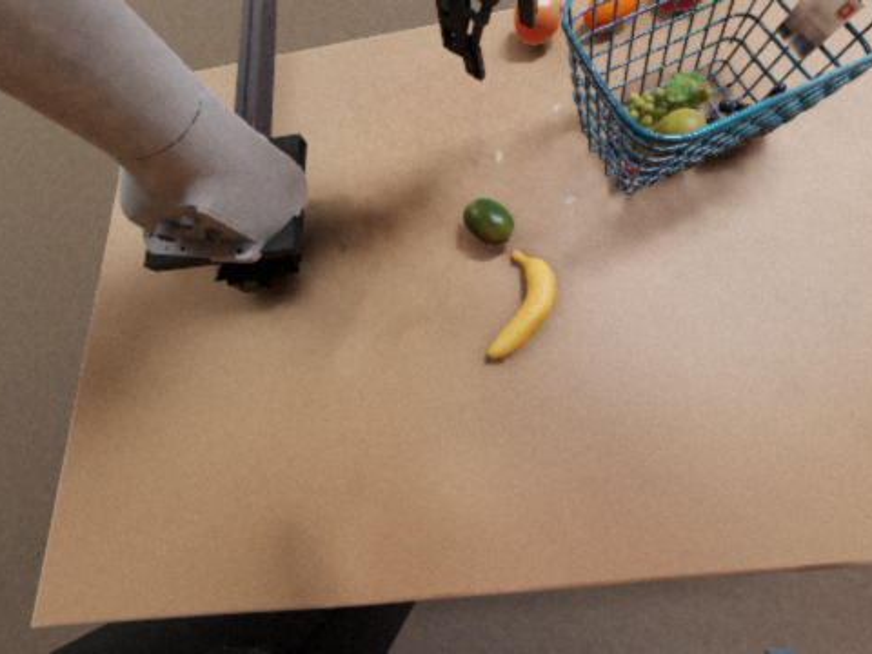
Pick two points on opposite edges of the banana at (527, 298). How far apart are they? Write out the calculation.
Physical span ≈ 13.1 cm
Opposite edges: (514, 352), (537, 259)
Apparent span = √((537 − 514)² + (352 − 259)²) = 96 px
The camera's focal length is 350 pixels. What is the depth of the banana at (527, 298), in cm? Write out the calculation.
Distance = focal length × physical span / apparent span = 350 × 13.1 / 96 = 47.8 cm
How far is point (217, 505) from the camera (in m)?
0.478
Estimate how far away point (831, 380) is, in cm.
43.7
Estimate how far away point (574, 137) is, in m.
0.555
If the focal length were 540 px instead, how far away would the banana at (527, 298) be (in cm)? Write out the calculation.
Distance = focal length × physical span / apparent span = 540 × 13.1 / 96 = 73.7 cm
